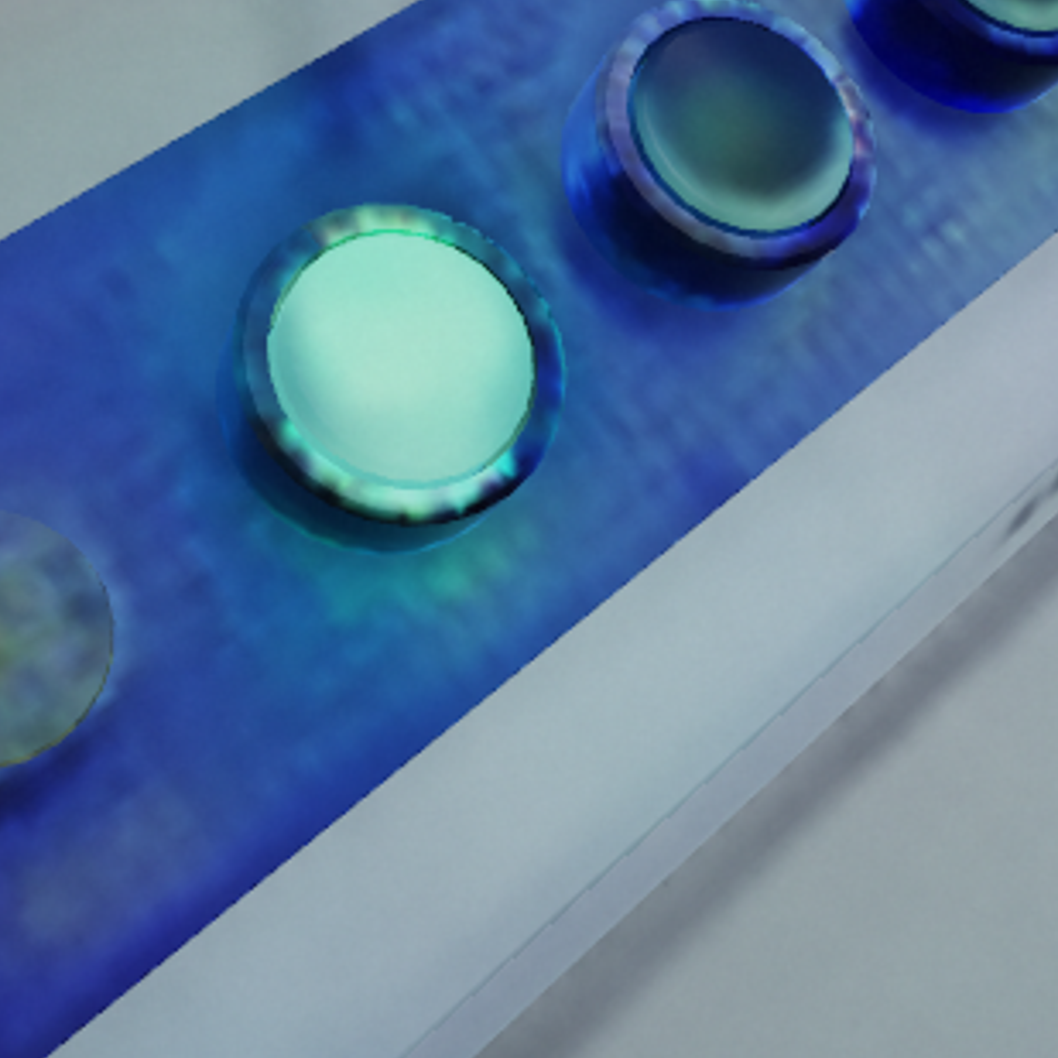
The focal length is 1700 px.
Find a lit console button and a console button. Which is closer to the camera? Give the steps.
Lit console button: pixel (385, 388), depth ≈ 16.2 cm
Console button: pixel (775, 111), depth ≈ 18.6 cm
Comparison: 16.2 < 18.6
Answer: lit console button
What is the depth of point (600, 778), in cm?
17.1
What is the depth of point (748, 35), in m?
0.188
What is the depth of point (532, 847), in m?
0.167
